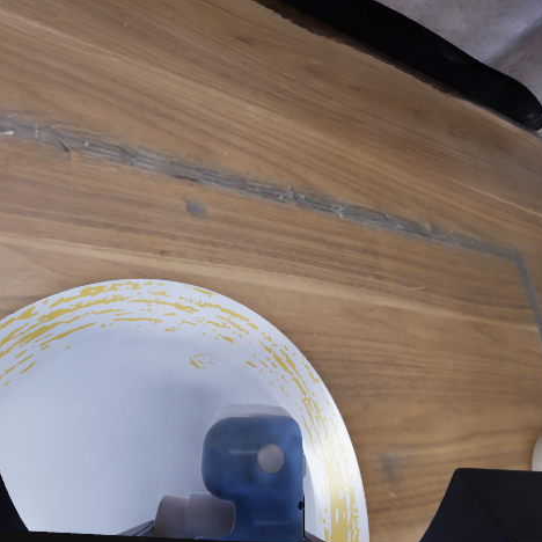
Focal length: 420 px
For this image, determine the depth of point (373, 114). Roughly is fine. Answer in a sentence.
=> Its depth is about 0.49 m.
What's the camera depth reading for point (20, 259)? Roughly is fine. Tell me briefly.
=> Around 0.23 m.
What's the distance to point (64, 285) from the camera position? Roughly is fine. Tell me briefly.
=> Close to 0.24 m.
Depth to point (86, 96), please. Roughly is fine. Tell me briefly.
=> Around 0.29 m.
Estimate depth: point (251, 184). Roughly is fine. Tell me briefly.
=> Looks like 0.35 m.
